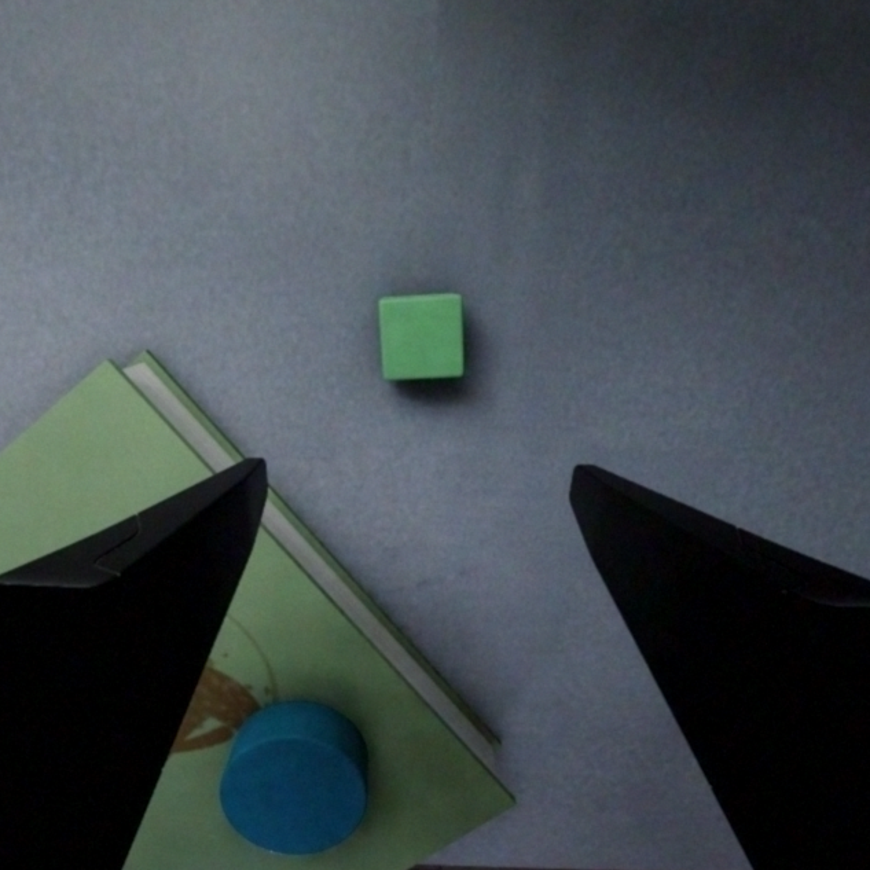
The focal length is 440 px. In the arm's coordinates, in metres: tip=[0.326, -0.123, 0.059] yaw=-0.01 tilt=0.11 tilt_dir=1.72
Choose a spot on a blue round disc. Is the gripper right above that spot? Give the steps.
Blue round disc: at (316, 807)
Where the gripper would land: (409, 411)
Gap right in the image ~ -0.031 m
Gap up in the image ~ -0.136 m
Image right, in the arm's axes = (cos(yaw), sin(yaw)) = (cos(-0.01), sin(-0.01)) = (1.000, -0.010)
Image up, in the arm's axes = (-sin(yaw), cos(yaw)) = (0.010, 1.000)
Move = gap right * image right + gap up * image up = -0.031 * (1.000, -0.010) + (-0.136) * (0.010, 1.000) = (-0.032, -0.136) m
Goal = tip + move = (0.326, -0.123) + (-0.032, -0.136) = (0.294, -0.259) m
Length of the move = sqrt((-0.032)**2 + (-0.136)**2) = 0.140 m
Lined up (within 0.02 m)? 0.140 >= 0.02, so no
